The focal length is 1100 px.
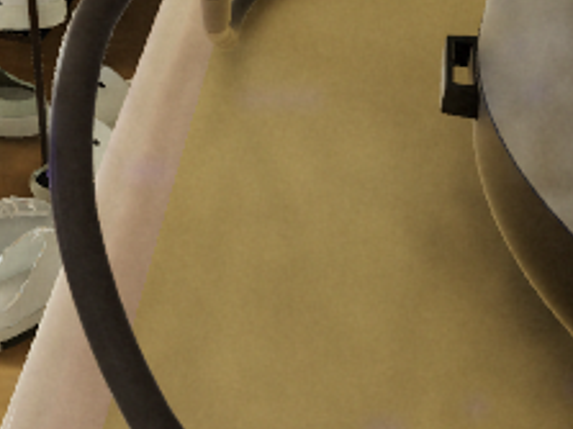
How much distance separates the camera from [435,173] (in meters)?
0.34

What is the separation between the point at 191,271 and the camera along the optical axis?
29.5cm

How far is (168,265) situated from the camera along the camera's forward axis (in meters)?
0.29

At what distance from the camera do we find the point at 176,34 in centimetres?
38.9

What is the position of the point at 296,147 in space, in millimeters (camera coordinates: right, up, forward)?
(3, 21, 340)

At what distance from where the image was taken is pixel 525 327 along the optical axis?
0.943 ft

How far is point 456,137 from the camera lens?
1.146 ft

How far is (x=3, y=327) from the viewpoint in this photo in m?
1.26

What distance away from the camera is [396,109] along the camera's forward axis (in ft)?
1.18

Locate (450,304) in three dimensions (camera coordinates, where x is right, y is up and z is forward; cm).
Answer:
(4.3, -2.4, 29.2)

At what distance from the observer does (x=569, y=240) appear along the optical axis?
0.24 meters
